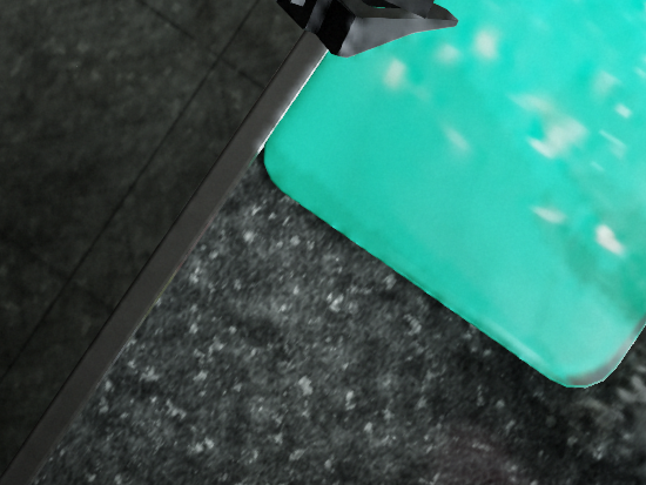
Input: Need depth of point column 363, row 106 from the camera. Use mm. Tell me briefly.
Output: Its depth is about 582 millimetres.
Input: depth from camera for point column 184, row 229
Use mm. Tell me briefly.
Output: Looks like 590 millimetres.
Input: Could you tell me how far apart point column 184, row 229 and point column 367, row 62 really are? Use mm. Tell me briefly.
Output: 170 millimetres or so.
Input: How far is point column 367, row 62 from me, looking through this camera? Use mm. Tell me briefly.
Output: Roughly 578 millimetres.
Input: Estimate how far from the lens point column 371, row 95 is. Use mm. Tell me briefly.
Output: The depth is 580 millimetres.
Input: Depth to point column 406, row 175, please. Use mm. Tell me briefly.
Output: 585 millimetres.
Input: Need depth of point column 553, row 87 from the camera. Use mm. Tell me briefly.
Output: I'd say 571 millimetres.
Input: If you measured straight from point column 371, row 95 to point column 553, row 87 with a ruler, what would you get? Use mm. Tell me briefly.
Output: I'd say 125 millimetres.
